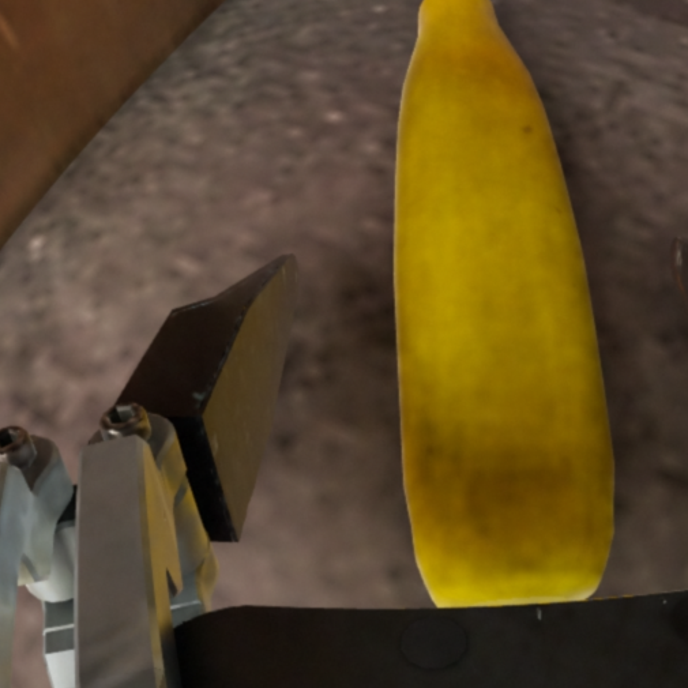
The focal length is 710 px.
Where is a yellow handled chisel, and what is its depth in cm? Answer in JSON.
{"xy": [465, 138], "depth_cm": 12.4}
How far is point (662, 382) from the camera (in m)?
0.13
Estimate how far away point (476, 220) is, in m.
0.11
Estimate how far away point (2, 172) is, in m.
0.15
